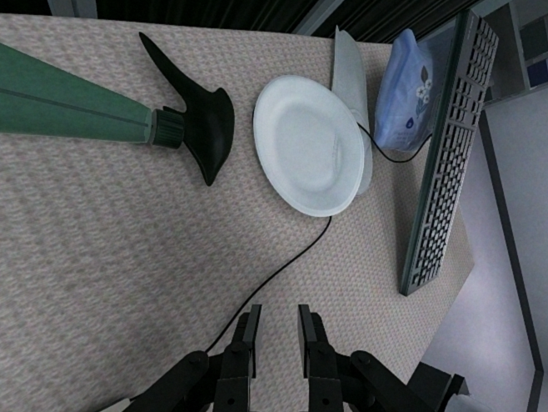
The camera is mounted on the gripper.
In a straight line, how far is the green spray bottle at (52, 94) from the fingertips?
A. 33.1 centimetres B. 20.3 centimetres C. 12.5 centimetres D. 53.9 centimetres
B. 20.3 centimetres

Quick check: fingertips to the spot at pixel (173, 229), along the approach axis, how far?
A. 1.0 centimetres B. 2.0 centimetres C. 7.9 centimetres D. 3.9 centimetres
C. 7.9 centimetres

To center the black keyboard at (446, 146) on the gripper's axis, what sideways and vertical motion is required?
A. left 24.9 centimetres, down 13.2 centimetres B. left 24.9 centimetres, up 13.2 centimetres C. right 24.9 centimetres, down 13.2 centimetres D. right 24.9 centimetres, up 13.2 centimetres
D. right 24.9 centimetres, up 13.2 centimetres

